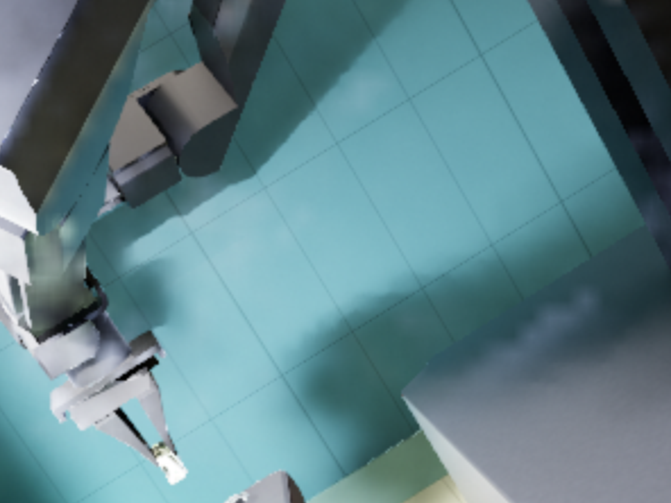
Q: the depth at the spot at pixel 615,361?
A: Around 0.66m.
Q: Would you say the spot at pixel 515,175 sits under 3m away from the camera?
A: Yes.
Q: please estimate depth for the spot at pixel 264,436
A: Around 1.25m.
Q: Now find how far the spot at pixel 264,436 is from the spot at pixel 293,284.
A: Around 0.23m.
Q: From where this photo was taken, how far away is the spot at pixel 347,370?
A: Around 1.26m.
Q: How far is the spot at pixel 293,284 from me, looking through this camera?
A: Around 1.25m.
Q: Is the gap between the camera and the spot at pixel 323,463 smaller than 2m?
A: Yes.
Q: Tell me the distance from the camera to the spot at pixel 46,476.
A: Around 1.21m.
